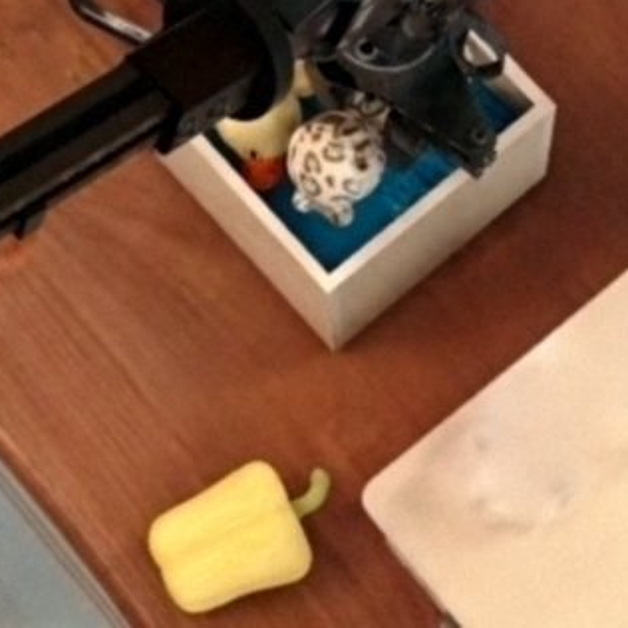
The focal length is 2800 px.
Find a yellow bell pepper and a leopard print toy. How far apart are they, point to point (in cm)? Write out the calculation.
Yellow bell pepper: pixel (203, 551), depth ≈ 106.3 cm
Leopard print toy: pixel (346, 148), depth ≈ 103.5 cm
Difference in the image plane ≈ 16.2 cm
Depth difference = 106.3 - 103.5 = 2.8 cm
Distance = √(difference in the image plane² + depth difference²) = √(16.2² + 2.8²) = 16.4 cm
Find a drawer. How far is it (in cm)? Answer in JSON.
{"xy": [408, 235], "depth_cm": 106.1}
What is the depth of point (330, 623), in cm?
109.2
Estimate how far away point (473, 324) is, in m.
1.128
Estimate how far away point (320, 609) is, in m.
1.094
